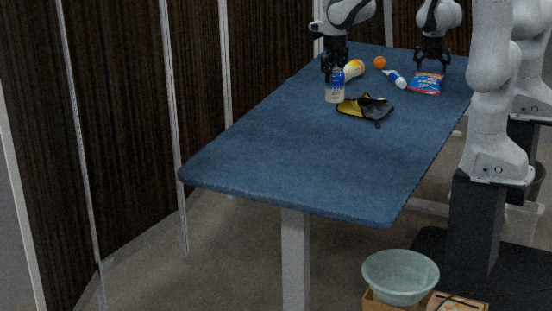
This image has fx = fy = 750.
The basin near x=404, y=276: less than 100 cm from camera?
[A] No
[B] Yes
[A]
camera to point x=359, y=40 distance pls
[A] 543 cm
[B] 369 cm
[B]
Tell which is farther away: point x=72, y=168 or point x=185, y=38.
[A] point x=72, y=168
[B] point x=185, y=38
[B]
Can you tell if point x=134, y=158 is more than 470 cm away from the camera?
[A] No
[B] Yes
[A]
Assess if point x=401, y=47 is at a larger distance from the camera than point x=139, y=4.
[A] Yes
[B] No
[A]
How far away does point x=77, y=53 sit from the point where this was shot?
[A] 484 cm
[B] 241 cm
[B]
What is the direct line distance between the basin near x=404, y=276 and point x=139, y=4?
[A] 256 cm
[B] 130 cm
[B]
